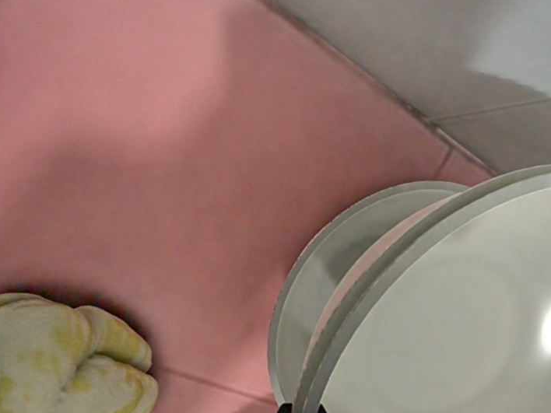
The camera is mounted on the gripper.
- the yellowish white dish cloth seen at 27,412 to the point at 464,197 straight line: 19.4 cm
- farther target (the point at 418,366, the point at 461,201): The point at 418,366
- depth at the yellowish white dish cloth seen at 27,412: 15.0 cm
